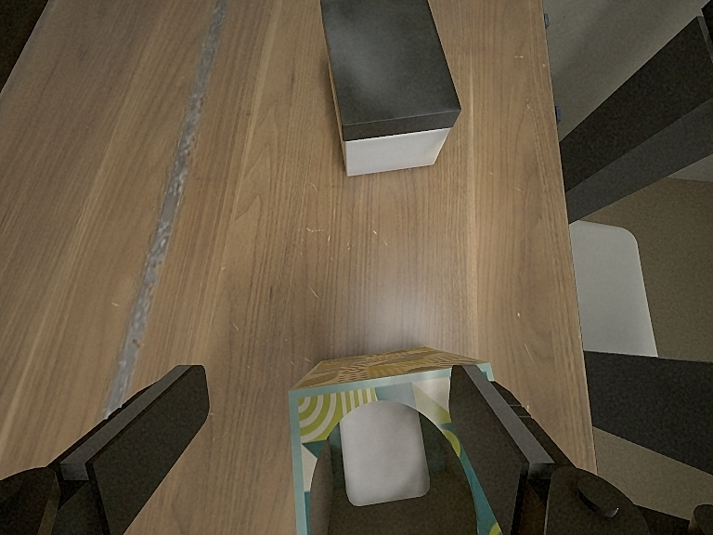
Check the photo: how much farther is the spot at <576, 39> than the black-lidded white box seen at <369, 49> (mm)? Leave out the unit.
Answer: 532
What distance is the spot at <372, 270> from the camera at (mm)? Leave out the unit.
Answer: 282
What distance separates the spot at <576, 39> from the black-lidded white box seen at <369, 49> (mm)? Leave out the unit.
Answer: 982
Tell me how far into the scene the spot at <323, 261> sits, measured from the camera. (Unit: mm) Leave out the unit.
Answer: 285
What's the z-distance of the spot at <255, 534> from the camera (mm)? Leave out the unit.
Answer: 225
